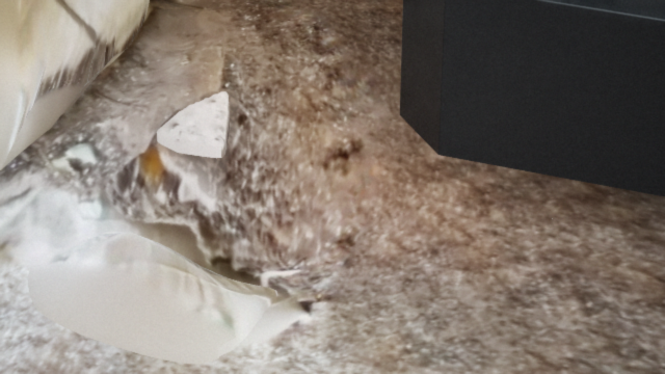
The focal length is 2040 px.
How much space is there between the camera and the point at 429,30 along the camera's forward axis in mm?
2119

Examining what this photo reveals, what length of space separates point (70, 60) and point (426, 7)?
40.8 centimetres

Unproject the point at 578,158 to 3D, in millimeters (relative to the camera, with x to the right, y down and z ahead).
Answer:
(255, -30, 2124)

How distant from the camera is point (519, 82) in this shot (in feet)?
6.88

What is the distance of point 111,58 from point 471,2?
48.5 cm

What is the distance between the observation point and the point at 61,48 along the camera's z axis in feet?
7.29

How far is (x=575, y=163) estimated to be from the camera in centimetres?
212.9

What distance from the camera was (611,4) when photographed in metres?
2.02

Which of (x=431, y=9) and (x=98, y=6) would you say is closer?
(x=431, y=9)

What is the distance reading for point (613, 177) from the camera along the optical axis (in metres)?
2.12

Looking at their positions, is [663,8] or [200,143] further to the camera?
[200,143]

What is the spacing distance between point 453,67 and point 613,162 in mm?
193

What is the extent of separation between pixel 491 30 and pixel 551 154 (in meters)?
0.15

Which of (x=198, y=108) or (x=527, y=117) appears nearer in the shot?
(x=527, y=117)

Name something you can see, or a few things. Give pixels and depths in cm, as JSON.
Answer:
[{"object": "white chunk", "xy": [193, 125], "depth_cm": 226.9}]

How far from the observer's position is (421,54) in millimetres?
2152

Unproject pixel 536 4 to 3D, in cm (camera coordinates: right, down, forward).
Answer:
(20.4, -18.2, 203.8)

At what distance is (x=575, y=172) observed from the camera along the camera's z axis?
7.006 feet
